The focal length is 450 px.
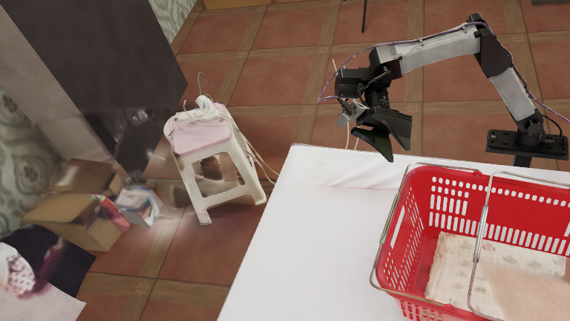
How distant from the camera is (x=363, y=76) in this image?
3.542 ft

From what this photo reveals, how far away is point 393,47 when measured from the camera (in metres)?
1.049

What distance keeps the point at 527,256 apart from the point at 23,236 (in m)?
2.122

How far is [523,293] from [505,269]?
0.067 metres

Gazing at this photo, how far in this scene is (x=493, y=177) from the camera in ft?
3.219

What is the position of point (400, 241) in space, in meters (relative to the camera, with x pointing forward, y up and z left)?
(1.002, -0.181, -0.257)

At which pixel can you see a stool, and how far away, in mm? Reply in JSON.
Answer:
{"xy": [220, 140], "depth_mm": 1981}

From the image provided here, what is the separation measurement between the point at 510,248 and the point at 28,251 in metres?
2.063

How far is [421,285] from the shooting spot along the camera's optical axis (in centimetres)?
109.4

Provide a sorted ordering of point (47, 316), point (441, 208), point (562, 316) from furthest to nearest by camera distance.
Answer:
point (47, 316)
point (441, 208)
point (562, 316)

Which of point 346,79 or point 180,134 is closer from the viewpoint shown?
point 346,79

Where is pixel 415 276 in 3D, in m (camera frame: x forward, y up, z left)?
(1.099, -0.284, -0.320)

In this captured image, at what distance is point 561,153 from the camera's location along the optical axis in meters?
1.239

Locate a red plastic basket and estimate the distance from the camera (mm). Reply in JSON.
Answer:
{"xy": [534, 218], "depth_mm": 998}

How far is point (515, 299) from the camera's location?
963mm

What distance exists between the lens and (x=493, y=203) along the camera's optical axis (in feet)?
3.352

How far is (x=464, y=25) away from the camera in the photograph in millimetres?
1010

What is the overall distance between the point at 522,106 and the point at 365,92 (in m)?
0.414

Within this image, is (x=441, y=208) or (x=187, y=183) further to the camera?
(x=187, y=183)
